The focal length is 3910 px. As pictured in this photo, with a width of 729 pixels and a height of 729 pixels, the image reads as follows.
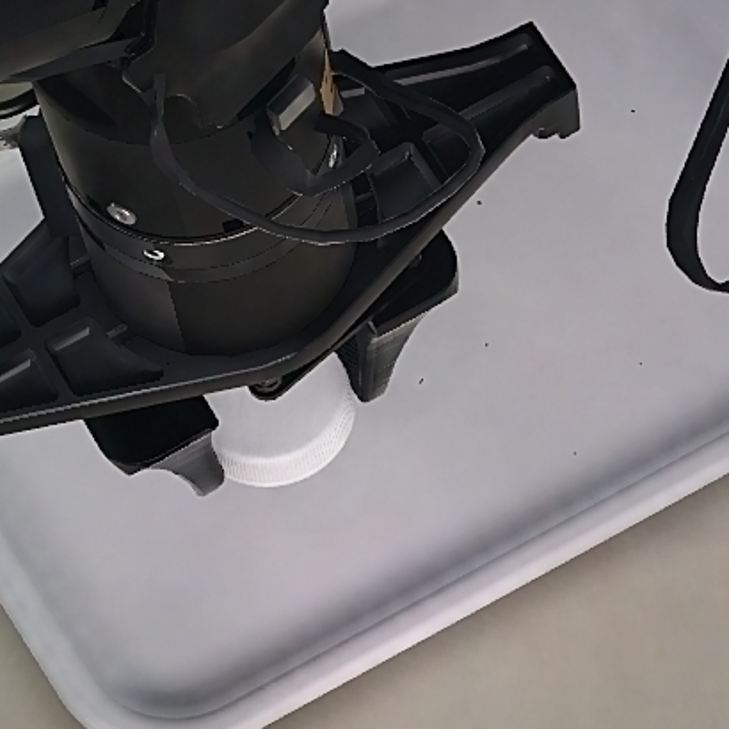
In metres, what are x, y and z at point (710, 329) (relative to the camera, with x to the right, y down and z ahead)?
(0.091, -0.009, 1.030)

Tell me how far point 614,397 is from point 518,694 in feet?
0.288

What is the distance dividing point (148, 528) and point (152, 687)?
0.045 metres

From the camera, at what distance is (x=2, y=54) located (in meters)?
0.653

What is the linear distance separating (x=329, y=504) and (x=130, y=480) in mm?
52

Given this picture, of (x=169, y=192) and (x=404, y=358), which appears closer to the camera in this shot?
(x=169, y=192)

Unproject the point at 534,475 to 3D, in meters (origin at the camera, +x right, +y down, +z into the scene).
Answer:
(0.044, 0.029, 1.009)

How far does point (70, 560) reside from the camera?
39.40 inches

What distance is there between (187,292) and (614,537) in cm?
23.7

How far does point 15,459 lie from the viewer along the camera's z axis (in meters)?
1.016

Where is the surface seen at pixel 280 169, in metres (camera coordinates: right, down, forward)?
(-0.016, -0.036, 0.720)

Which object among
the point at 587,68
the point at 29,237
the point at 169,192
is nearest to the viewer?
the point at 169,192

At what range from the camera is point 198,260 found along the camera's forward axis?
0.784m

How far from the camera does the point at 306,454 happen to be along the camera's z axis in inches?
35.61

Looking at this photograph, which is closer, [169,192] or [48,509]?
[169,192]

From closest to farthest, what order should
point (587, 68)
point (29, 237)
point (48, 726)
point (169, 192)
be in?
point (169, 192), point (29, 237), point (48, 726), point (587, 68)

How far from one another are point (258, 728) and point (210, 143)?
0.261m

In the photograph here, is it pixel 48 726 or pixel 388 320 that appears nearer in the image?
pixel 388 320

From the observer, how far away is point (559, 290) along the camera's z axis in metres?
1.037

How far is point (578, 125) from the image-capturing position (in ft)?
2.812

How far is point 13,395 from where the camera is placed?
82.9 centimetres

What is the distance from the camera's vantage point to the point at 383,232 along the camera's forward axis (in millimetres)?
738

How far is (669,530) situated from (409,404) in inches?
2.99
